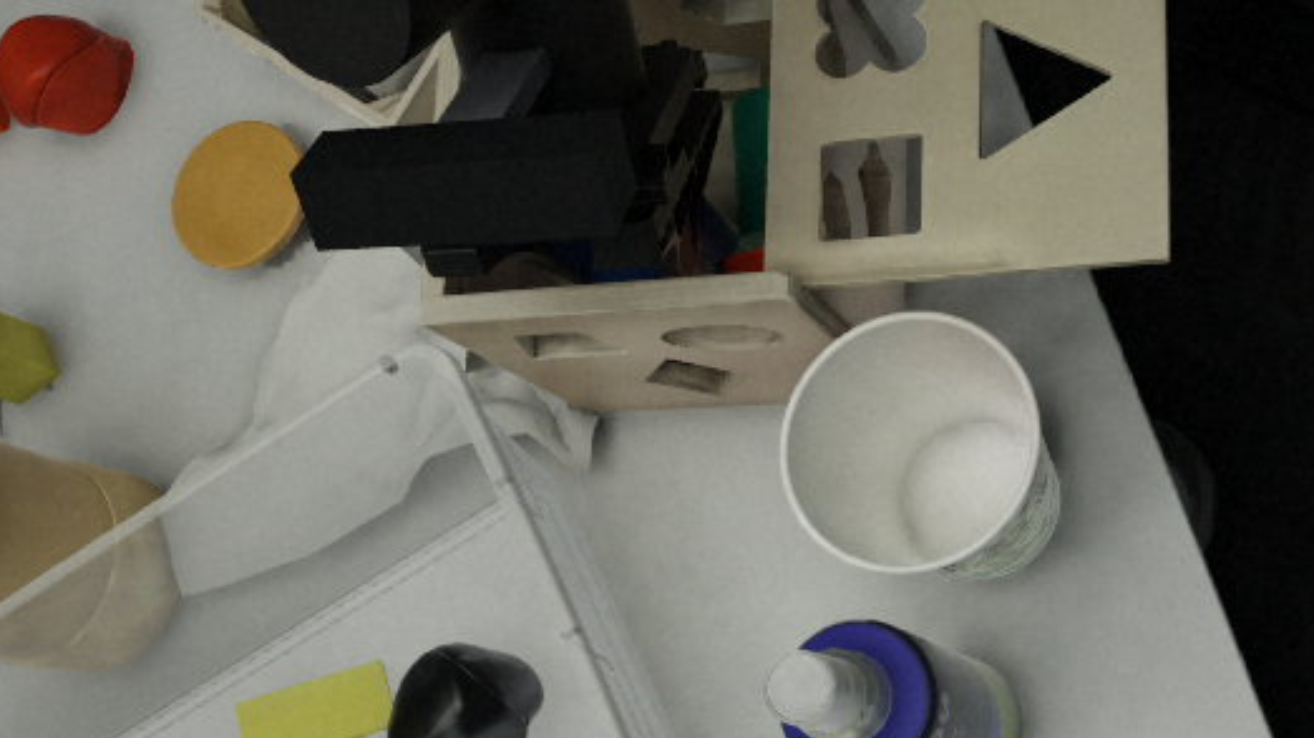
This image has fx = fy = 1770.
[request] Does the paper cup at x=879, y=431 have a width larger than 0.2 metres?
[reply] no
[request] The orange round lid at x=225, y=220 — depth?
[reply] 0.819 metres
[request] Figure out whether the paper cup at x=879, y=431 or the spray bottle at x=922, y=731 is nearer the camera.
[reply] the spray bottle
